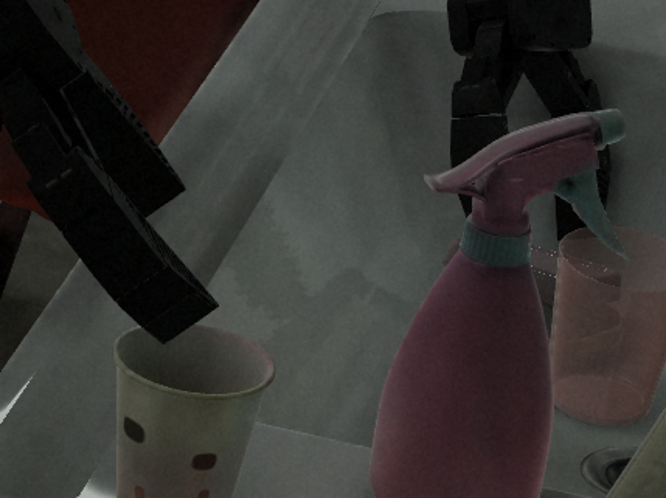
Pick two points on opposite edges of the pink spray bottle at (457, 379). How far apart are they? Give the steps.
True size: about 7.7 cm
Opposite edges: (389, 369), (553, 393)
Size in the image = sqrt((553 - 389)^2 + (393 - 369)^2) = 166 px
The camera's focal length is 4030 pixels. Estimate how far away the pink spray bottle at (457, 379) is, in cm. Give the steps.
Depth = focal length * true size / size in the image = 4030 * 7.7 / 166 = 186.9 cm
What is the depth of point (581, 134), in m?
1.84
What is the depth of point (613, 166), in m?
2.50
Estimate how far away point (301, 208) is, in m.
2.28
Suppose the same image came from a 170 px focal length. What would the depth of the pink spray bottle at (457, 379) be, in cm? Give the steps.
Depth = focal length * true size / size in the image = 170 * 7.7 / 166 = 7.9 cm
